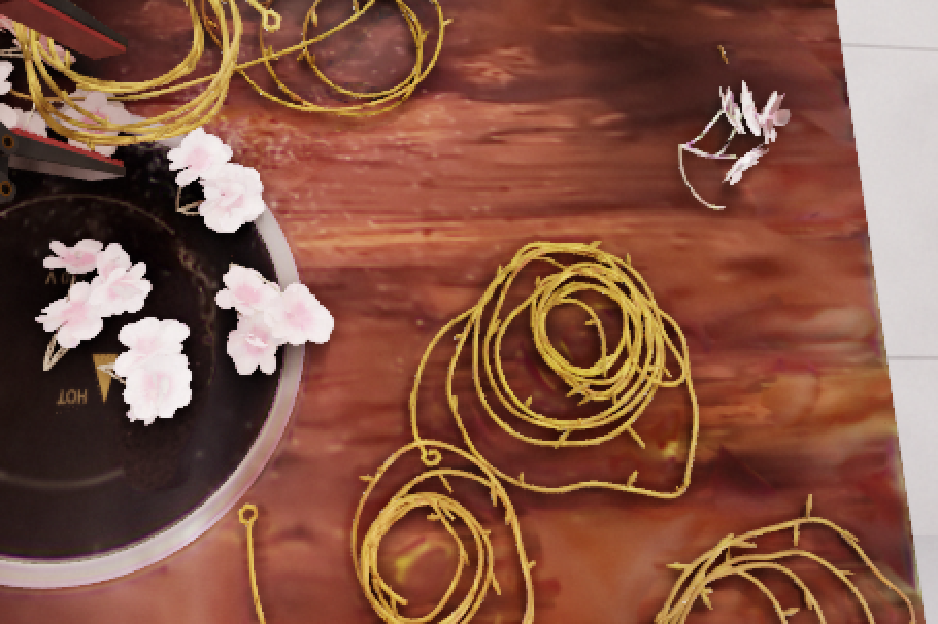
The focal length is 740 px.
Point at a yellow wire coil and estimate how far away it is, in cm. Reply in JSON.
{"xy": [681, 610], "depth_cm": 50.1}
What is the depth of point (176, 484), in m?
0.49
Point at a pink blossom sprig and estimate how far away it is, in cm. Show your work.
Position in the image: (227, 194)
Edge pixels: (171, 151), (251, 220)
Size in the image = sqrt((251 - 171)^2 + (220 - 151)^2) = 106 px
Real size: about 7.1 cm
Distance from the camera = focal length * real size / size in the image = 740 * 7.1 / 106 = 49.6 cm
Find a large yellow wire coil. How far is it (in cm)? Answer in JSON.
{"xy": [551, 357], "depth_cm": 52.0}
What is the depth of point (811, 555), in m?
0.53
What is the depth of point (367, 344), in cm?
51.9
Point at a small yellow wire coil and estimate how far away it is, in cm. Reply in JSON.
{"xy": [207, 99], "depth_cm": 40.5}
